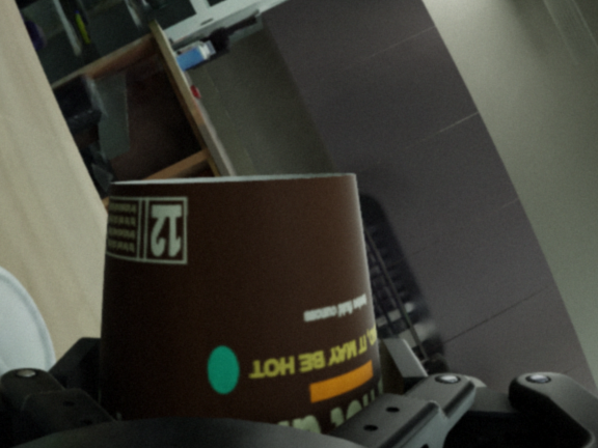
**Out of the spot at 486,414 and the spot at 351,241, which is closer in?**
The spot at 486,414.

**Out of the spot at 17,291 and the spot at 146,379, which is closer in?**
The spot at 146,379.

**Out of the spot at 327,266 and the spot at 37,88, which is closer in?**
The spot at 327,266.

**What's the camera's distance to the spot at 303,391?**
0.139 m.

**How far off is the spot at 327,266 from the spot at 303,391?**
0.027 m.

